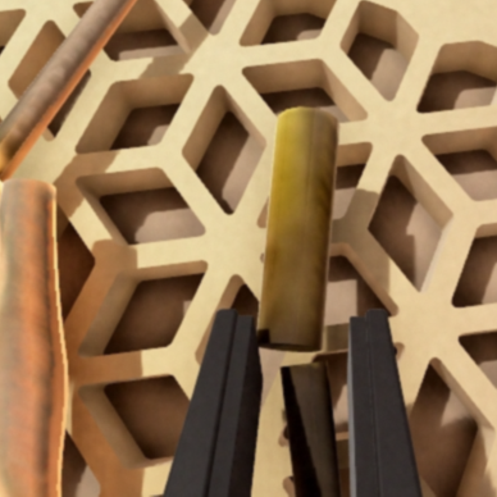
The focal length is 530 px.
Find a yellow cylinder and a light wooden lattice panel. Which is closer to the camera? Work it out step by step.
Yellow cylinder: pixel (314, 141), depth ~ 11.7 cm
Light wooden lattice panel: pixel (480, 39), depth ~ 15.9 cm
Comparison: 11.7 < 15.9
Closer to the camera: yellow cylinder
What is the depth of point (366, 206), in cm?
14.6
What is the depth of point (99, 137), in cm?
15.9
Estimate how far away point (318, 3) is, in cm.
17.3
